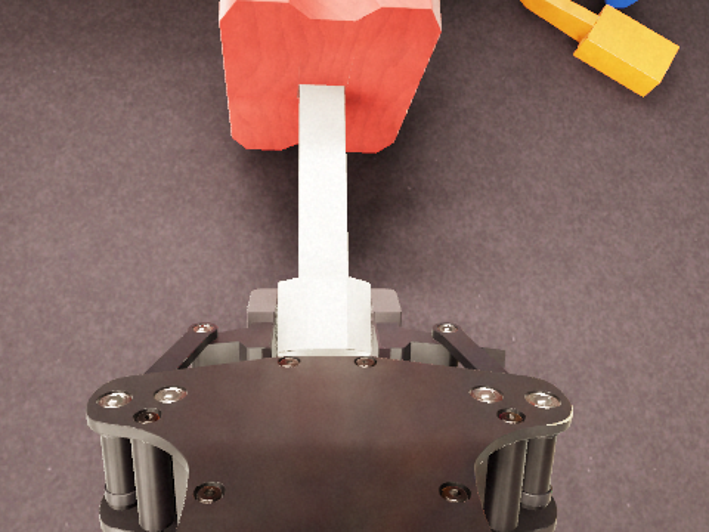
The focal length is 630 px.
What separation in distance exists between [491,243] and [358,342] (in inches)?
3.71

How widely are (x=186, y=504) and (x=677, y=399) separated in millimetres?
207

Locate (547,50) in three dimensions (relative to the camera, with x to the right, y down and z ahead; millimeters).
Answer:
(81, -90, 269)

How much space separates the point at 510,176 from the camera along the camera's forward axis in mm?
252

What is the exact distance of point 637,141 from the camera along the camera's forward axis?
10.40 inches

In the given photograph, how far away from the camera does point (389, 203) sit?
9.51 inches

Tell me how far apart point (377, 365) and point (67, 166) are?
157 millimetres

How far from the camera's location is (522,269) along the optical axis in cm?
24.3

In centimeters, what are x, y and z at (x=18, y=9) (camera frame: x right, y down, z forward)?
(-13.2, -10.1, 24.0)

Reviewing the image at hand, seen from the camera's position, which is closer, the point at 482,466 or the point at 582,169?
the point at 482,466

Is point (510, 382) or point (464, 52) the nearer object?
point (510, 382)

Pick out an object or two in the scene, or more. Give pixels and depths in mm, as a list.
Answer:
- bar (309, 315): 167 mm

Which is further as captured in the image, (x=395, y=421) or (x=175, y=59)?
(x=175, y=59)

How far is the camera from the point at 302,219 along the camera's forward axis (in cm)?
18.4

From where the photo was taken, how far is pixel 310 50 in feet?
0.585

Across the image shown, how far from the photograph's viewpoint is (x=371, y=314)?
173 millimetres

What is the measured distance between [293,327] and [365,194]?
8.7 cm

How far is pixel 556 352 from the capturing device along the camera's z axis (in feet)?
0.775
